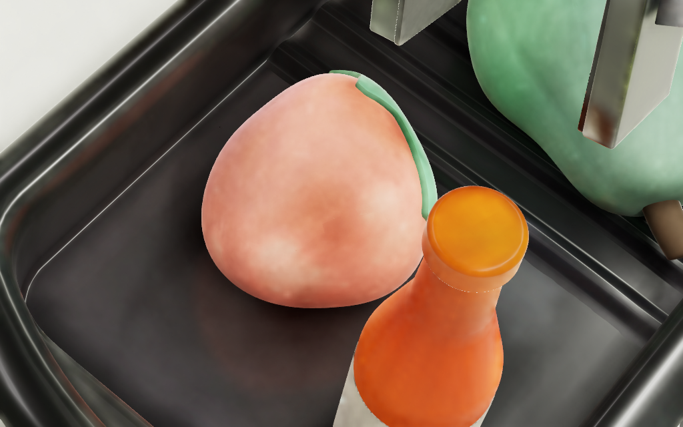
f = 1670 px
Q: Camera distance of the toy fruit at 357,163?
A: 360 millimetres
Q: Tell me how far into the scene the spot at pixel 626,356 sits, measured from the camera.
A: 398 millimetres
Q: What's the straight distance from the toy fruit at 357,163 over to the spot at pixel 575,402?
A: 81 millimetres
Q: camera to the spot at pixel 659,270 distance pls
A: 410 millimetres
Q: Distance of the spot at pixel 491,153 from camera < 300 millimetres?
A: no
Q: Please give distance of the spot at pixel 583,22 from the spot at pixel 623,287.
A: 66 millimetres
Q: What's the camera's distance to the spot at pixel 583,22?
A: 388 millimetres
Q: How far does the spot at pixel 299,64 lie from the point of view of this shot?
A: 427 millimetres
